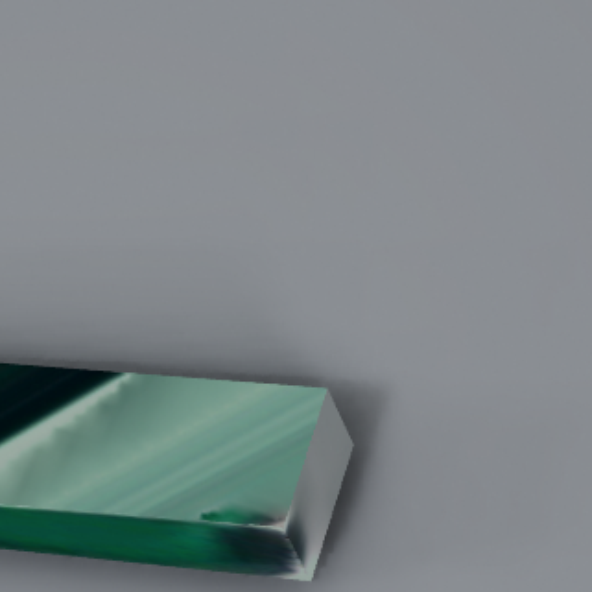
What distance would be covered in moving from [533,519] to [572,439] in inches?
0.49

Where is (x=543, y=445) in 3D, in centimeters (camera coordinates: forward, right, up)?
(52.7, 3.2, -1.9)

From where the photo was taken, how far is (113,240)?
1.776 feet

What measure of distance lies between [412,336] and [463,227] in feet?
0.058

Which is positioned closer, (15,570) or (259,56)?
(15,570)

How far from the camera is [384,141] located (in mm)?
548

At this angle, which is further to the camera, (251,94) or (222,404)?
(251,94)

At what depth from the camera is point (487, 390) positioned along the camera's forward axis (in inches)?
20.88

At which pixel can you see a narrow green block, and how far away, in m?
(0, 436), 0.514 m

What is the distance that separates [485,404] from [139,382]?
47 millimetres

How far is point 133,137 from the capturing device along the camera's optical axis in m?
0.548

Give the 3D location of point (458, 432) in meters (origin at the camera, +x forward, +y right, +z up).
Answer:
(0.528, 0.021, -0.018)

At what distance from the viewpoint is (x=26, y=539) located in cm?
51.7

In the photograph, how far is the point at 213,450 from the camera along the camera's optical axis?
0.511 m

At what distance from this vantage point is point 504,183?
0.544 metres

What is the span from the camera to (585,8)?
557 millimetres

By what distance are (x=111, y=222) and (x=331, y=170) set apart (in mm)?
30
